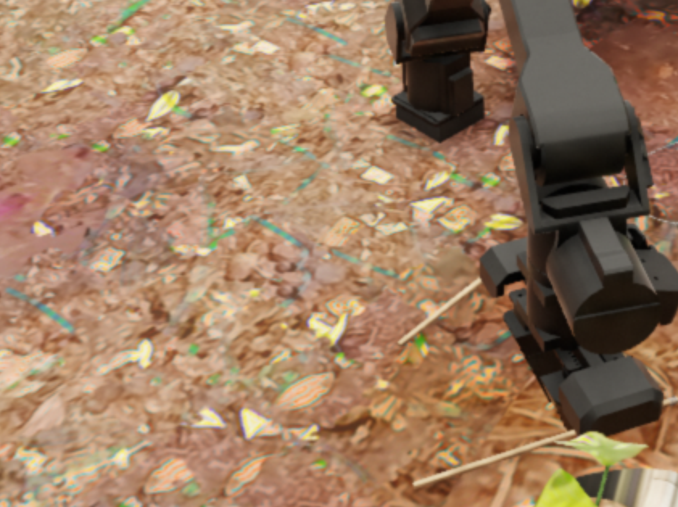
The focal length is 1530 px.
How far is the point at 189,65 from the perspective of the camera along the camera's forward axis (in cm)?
157.7

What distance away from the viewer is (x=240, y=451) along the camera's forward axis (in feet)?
3.83

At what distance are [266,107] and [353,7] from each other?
19.7 centimetres

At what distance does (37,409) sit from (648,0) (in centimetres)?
77.8

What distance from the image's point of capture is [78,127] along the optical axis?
1509 mm

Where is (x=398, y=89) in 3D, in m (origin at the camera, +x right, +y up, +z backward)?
(0.059, 0.162, -1.510)

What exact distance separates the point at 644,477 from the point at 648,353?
29.1 cm

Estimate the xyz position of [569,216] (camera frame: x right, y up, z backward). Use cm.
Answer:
(14.3, 2.3, -94.1)

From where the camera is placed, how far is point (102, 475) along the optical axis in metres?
1.17

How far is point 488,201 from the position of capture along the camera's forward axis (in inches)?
53.55

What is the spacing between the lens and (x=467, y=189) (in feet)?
4.52

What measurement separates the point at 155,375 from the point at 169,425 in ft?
0.19

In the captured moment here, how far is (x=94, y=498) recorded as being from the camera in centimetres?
115.2

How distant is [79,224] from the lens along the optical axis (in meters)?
1.39

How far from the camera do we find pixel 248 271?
1.32m

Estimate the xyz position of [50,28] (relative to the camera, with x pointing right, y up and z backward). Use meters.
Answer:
(-0.301, 0.237, -1.649)
